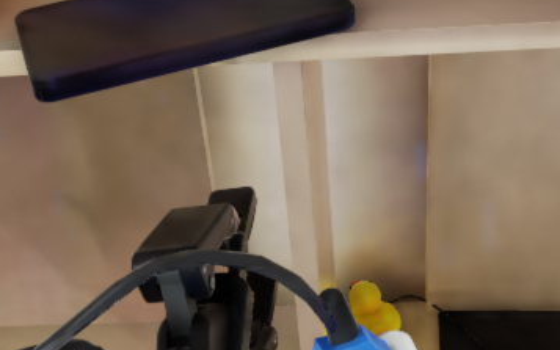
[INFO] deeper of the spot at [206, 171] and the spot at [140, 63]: the spot at [206, 171]
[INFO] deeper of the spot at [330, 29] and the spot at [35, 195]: the spot at [35, 195]
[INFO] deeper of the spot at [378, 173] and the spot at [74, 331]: the spot at [378, 173]
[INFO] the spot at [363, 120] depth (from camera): 100 centimetres
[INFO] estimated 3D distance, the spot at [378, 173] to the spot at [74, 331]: 74 centimetres
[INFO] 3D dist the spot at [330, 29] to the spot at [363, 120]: 40 centimetres
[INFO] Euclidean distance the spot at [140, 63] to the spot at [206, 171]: 40 centimetres
